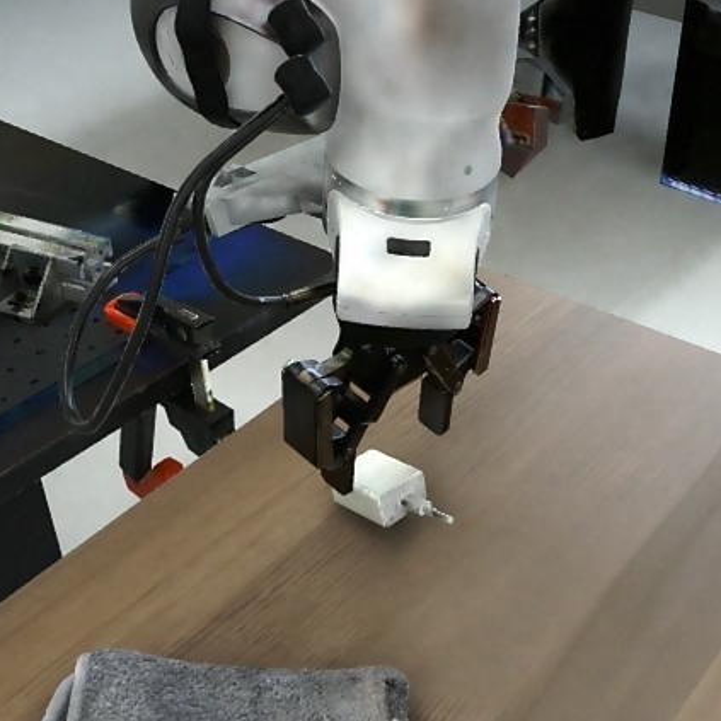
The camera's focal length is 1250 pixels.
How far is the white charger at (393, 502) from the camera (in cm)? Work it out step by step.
True size ≈ 4.2 cm
Edges: (382, 526), (412, 467)
Size in the image = √((412 - 382)² + (526 - 467)²) = 66 px
Depth = focal length · true size / size in the image = 1250 · 4.2 / 66 = 79.5 cm
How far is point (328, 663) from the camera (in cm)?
68.8
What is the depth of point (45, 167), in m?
1.14
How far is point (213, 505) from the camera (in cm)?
78.8
